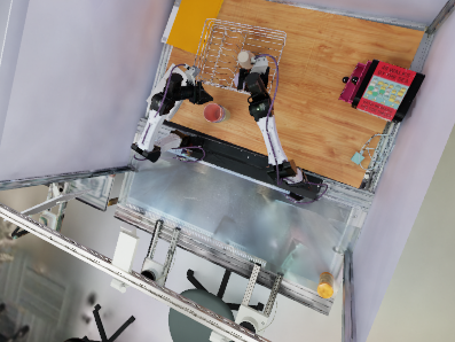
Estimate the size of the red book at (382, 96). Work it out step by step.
Physical size ≈ 20.0 cm
Opposite edges: (373, 115), (398, 66)
Apparent size = sqrt((398 - 373)^2 + (115 - 66)^2) = 55 px
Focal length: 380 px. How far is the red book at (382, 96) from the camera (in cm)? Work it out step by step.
Distance from the camera = focal length * physical size / apparent size = 380 * 20.0 / 55 = 138.2 cm
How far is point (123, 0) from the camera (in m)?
1.694
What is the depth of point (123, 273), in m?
1.061
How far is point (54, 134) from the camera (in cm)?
157.7
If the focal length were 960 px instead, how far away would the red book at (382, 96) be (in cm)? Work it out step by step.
Distance from the camera = focal length * physical size / apparent size = 960 * 20.0 / 55 = 349.1 cm
